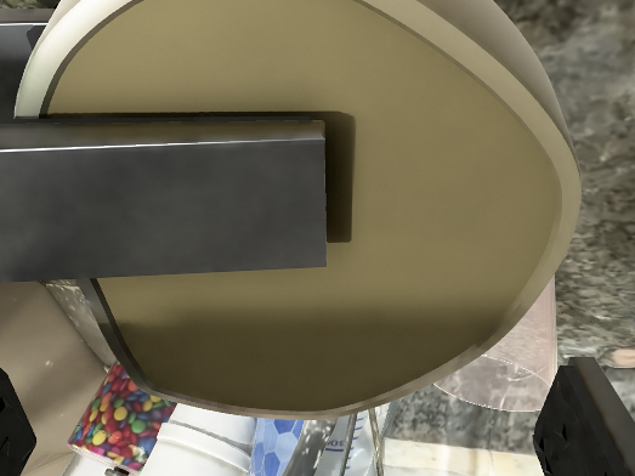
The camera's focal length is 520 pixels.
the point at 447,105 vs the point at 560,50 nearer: The point at 447,105.
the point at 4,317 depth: 68.8 cm.
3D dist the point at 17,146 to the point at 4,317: 73.5 cm.
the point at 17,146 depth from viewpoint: 6.4 cm.
